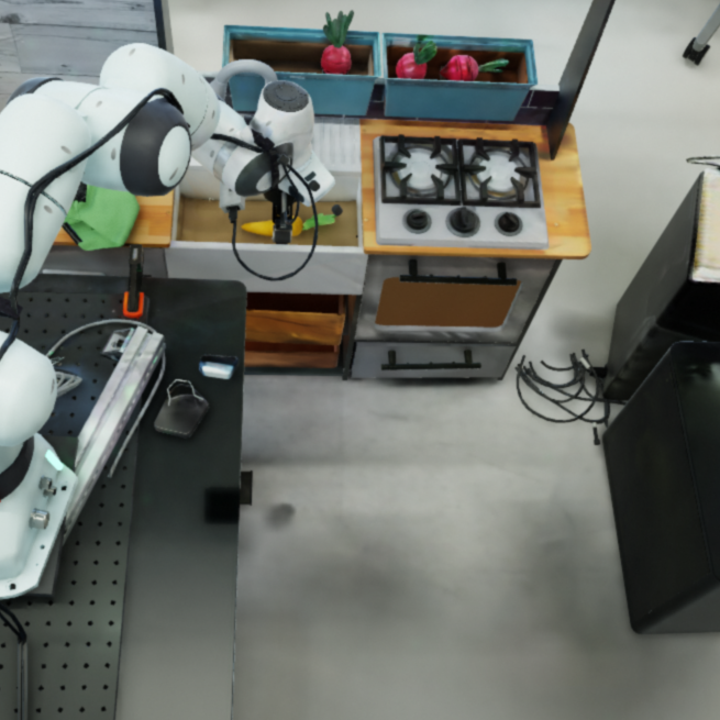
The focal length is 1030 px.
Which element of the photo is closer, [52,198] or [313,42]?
[52,198]

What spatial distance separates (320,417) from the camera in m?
2.217

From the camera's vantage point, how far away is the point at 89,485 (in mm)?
1353

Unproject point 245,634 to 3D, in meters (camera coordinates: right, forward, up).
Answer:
(-0.221, 2.007, -0.532)

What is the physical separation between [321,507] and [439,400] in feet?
1.164

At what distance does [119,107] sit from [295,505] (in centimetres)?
116.6

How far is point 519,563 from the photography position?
2.111 meters

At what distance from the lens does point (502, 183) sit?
1.797 m

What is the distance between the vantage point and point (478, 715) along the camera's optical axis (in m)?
1.976

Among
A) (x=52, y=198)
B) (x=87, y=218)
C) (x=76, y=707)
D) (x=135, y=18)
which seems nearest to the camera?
(x=52, y=198)

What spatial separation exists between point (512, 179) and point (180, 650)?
97.0 centimetres

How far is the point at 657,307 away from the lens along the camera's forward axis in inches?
77.93

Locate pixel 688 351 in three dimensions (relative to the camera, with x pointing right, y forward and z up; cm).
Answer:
(59.6, 185.2, 1.6)

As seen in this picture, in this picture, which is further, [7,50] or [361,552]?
[361,552]

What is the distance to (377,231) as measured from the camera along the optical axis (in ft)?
5.741

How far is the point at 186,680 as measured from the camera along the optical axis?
50.57 inches

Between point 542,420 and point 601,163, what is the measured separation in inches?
29.07

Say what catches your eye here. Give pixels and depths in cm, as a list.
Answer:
- oven drawer (373, 353): 211.9 cm
- black computer case (679, 510): 181.3 cm
- red radish (338, 65): 171.4 cm
